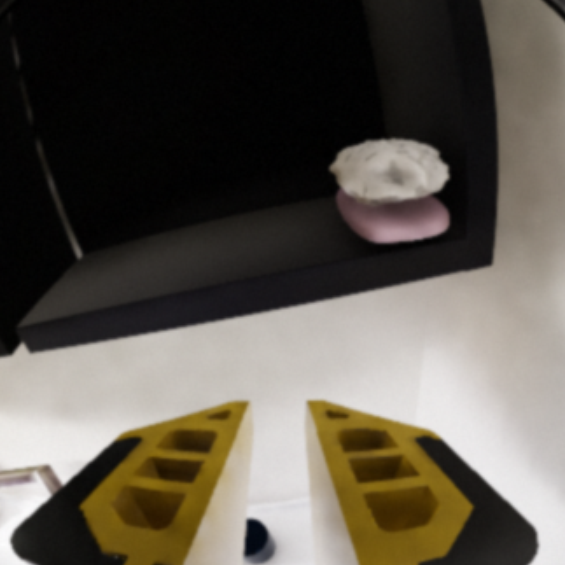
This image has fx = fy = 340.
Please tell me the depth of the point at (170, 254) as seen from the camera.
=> 17 centimetres
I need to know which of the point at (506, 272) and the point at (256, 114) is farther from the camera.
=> The point at (256, 114)
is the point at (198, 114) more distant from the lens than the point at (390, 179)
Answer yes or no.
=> Yes
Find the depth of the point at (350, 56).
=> 16 centimetres
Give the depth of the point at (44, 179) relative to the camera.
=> 18 centimetres
